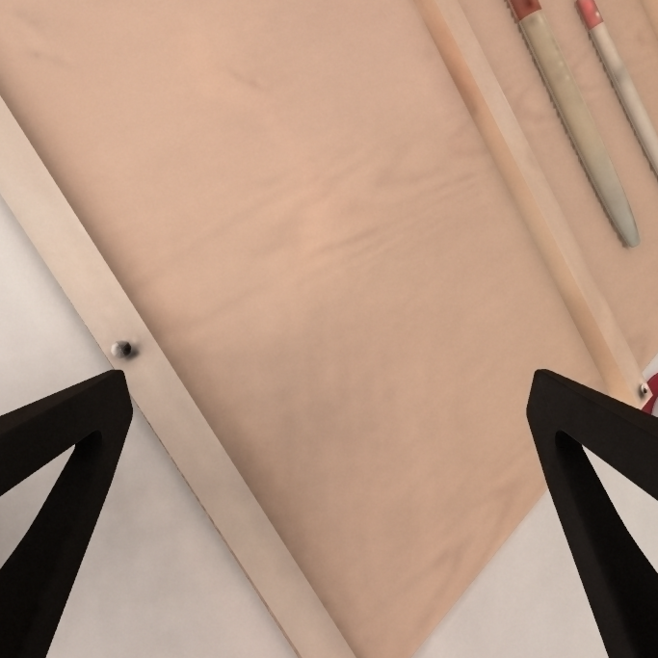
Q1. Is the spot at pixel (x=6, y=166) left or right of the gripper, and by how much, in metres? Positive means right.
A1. -0.132

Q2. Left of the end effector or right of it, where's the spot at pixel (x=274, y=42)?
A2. left

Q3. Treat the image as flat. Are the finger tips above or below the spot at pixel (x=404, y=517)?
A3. above

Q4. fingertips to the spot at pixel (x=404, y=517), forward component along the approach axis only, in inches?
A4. 3.5

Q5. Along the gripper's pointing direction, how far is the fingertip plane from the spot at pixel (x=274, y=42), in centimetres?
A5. 20.8

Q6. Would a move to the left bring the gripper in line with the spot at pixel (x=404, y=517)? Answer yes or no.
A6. no

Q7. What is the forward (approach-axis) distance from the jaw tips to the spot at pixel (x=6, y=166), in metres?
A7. 0.098

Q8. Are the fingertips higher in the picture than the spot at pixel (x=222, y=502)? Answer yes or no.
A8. yes

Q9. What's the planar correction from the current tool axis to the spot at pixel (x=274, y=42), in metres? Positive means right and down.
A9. -0.034, -0.081

